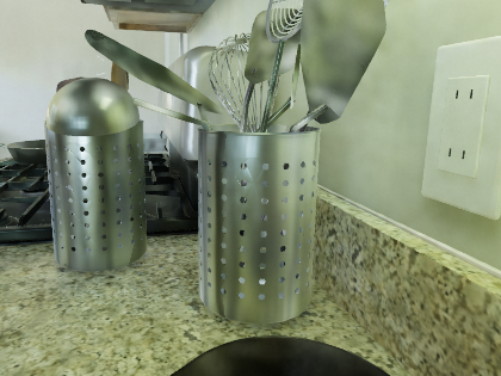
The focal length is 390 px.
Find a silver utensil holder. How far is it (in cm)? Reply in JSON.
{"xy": [92, 258], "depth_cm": 46.2}
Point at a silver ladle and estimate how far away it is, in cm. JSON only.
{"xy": [110, 110], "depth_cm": 31.4}
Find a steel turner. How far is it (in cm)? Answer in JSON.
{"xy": [329, 71], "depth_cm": 29.0}
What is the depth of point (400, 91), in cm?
33.9
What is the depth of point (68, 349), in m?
0.324
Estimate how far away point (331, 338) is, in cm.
34.2
